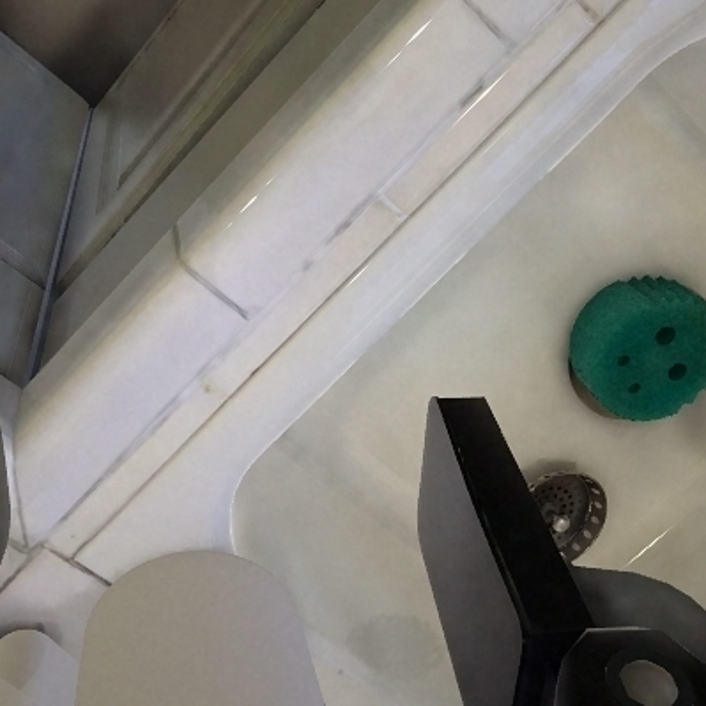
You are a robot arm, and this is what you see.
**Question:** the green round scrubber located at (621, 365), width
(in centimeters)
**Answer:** Roughly 9.7 centimeters

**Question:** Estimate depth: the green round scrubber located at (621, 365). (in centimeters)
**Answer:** Roughly 61.4 centimeters

